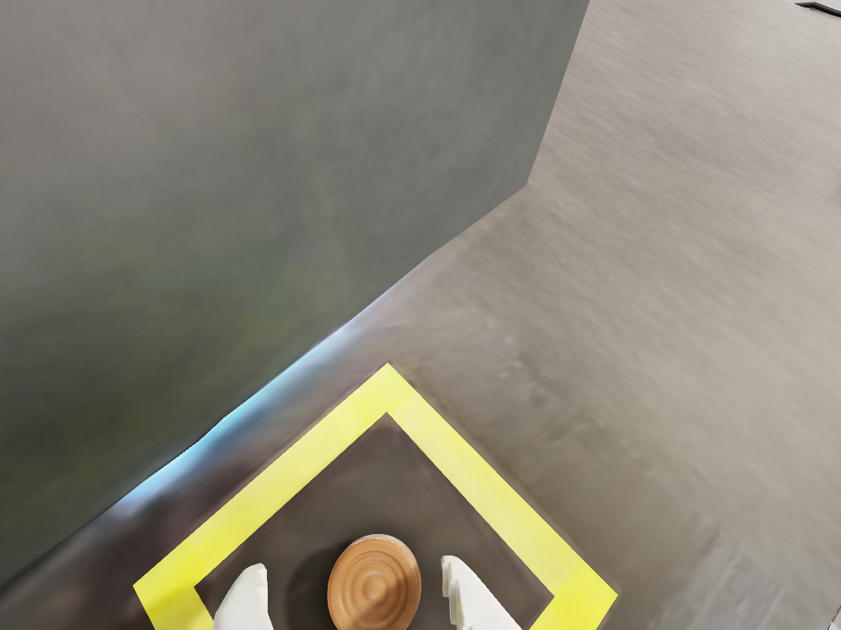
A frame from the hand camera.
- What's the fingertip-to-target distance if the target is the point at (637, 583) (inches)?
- I estimate 3.7 inches.
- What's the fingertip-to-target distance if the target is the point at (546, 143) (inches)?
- I estimate 9.6 inches.
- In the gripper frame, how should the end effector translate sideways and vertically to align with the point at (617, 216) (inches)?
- You'd move 4.7 inches right and 5.6 inches up.
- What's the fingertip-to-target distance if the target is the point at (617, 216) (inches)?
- I estimate 8.2 inches.
